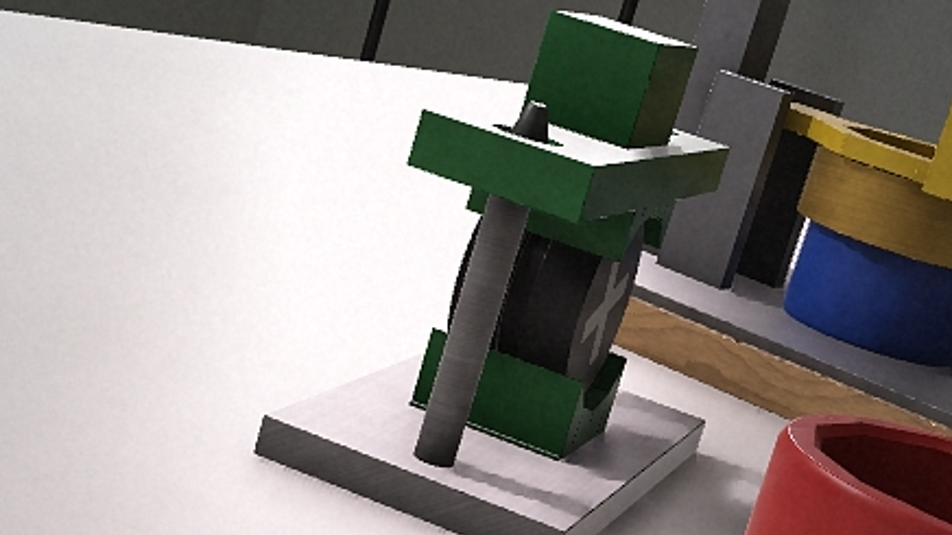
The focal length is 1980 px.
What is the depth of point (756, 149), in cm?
65.3
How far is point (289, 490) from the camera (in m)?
0.409
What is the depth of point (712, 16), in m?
0.674
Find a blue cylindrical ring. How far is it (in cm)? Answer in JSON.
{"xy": [924, 322], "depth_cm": 62.8}
